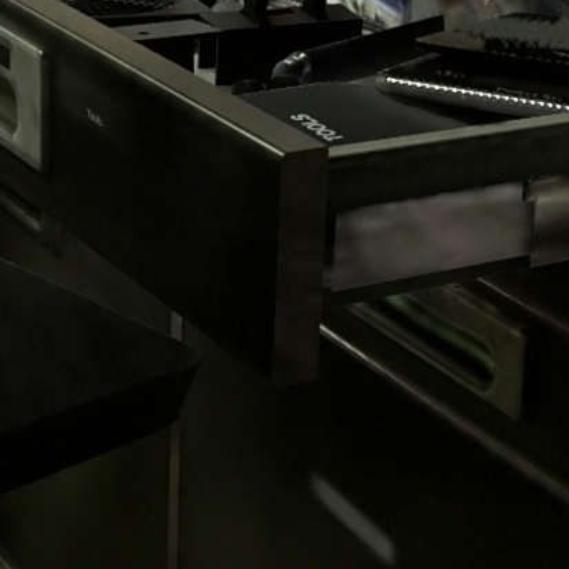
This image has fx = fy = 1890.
Depth reading at pixel column 555, row 171? Tell me briefly.

Around 74.1 cm.

Depth reading at pixel column 560, row 438? Tell me briefly.

Around 97.0 cm.

Depth reading at pixel column 546, row 164? Tell me briefly.

Around 73.7 cm.

Depth reading at pixel column 119, row 434? Tell me briefly.

Around 58.2 cm.

